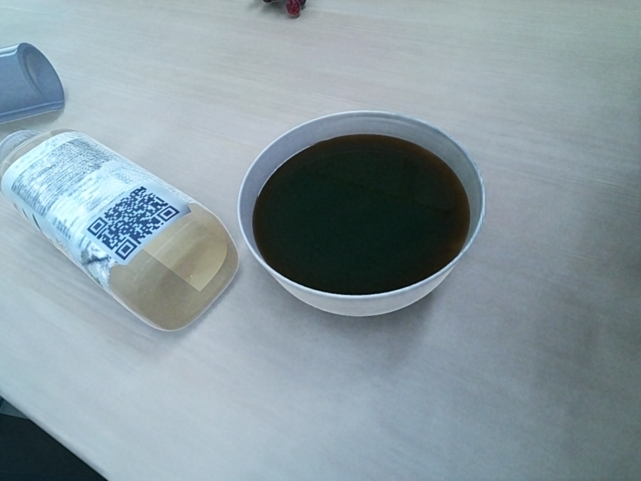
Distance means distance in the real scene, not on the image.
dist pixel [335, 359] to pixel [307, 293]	0.056 m
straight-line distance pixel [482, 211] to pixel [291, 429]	0.132 m
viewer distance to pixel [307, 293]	0.151 m
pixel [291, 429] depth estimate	0.172 m
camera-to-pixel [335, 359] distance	0.188 m
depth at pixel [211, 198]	0.263 m
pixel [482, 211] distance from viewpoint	0.158 m
